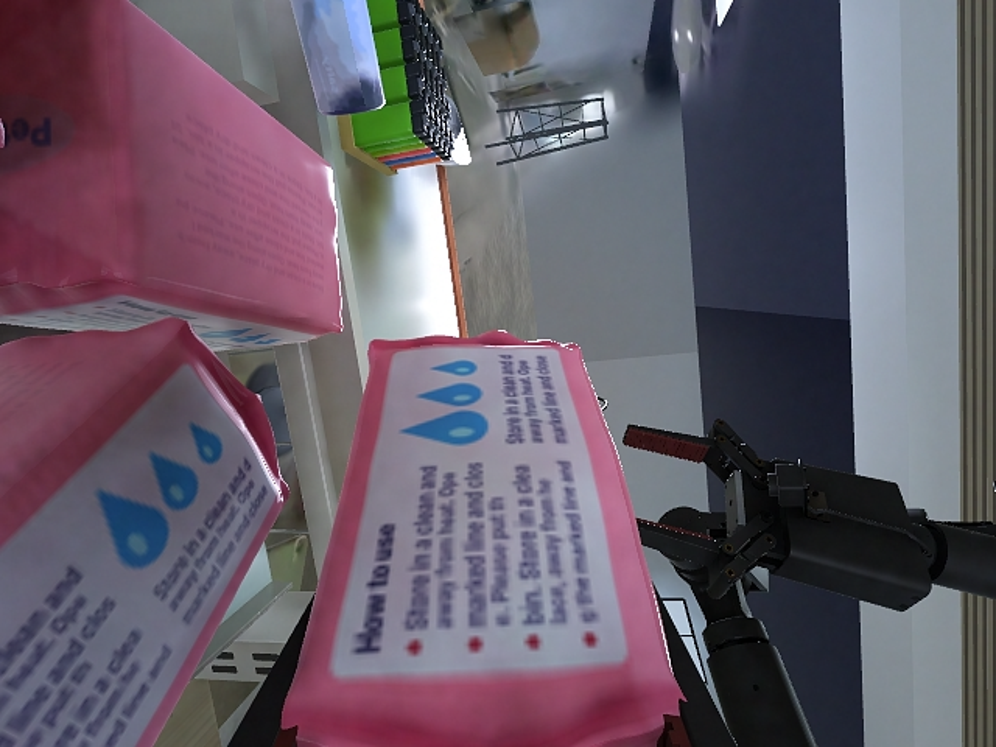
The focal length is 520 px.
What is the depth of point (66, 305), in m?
0.167
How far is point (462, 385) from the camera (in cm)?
16.8
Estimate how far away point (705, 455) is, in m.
0.461
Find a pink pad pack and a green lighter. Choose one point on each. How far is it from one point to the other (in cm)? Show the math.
Pink pad pack: at (427, 587), depth ≈ 11.1 cm
Green lighter: at (394, 123), depth ≈ 34.4 cm
Difference in the image plane ≈ 21.8 cm
Depth difference = 34.4 − 11.1 = 23.3 cm
Distance = √(difference in the image plane² + depth difference²) = √(21.8² + 23.3²) = 31.9 cm
